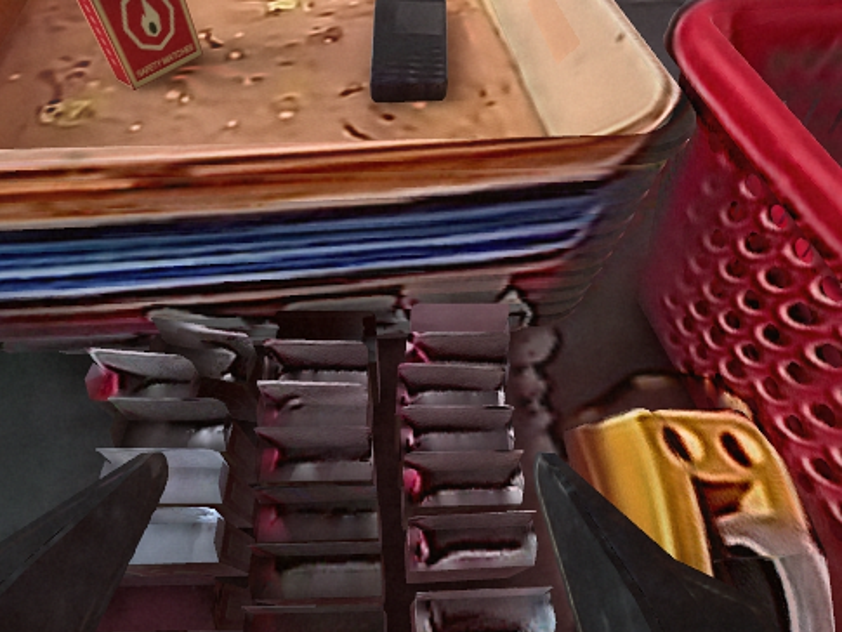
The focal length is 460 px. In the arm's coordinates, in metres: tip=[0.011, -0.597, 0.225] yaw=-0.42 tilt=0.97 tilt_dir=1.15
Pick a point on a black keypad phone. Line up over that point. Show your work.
Black keypad phone: pixel (421, 39)
Spot straight below the gripper: (378, 562)
Gap right in the image ≈ 0.023 m
Gap up in the image ≈ 0.311 m
Image right, in the arm's axes = (cos(yaw), sin(yaw)) = (cos(-0.42), sin(-0.42)) = (0.913, -0.408)
Image up, in the arm's axes = (-sin(yaw), cos(yaw)) = (0.408, 0.913)
Move = gap right × image right + gap up × image up = 0.023 × (0.913, -0.408) + 0.311 × (0.408, 0.913) = (0.148, 0.275) m
Goal = tip + move = (0.011, -0.597) + (0.148, 0.275) = (0.159, -0.322) m
Distance to move = √(0.148² + 0.275²) = 0.312 m
Already lined up (within 0.02 m)? 0.312 ≥ 0.02, so no
